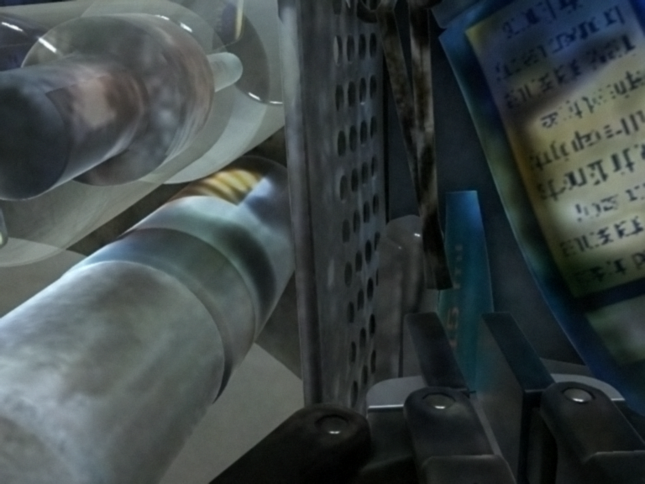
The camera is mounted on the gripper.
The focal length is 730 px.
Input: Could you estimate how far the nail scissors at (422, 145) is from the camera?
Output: Approx. 15.4 cm.
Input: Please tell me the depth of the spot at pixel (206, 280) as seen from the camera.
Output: Approx. 12.6 cm.
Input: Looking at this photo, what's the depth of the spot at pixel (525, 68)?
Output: Approx. 15.2 cm.
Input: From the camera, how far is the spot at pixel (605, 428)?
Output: Approx. 11.7 cm.
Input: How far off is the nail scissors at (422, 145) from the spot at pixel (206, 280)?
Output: Approx. 5.6 cm.
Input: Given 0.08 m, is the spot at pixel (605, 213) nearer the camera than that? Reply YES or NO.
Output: NO.
